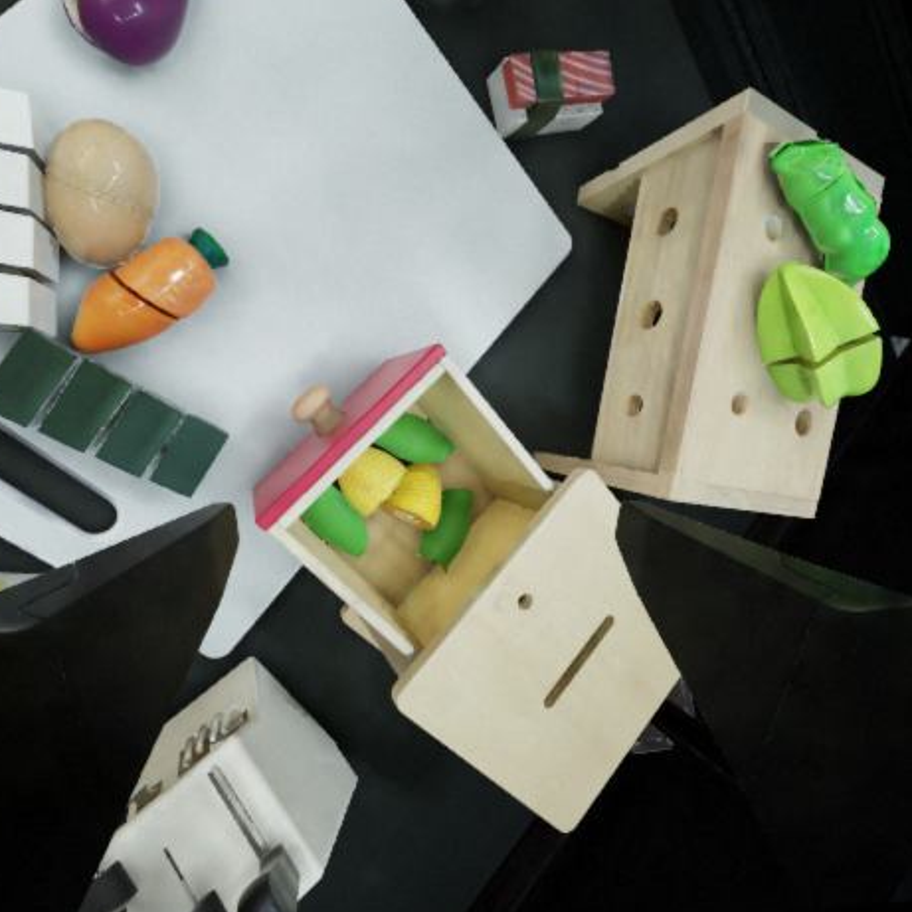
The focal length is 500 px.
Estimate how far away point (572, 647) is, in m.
0.27
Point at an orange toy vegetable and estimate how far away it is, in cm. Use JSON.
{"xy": [169, 285], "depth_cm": 23.3}
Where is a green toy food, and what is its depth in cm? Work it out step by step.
Position in the image: (816, 299)
Endpoints: (817, 269), (817, 362)
Apparent span = 362 - 269 = 93 px
Actual span ~ 4.4 cm
Distance from the camera = focal length * actual span / apparent span = 500 * 4.4 / 93 = 23.7 cm
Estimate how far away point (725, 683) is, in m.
0.08
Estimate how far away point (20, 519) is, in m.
0.25
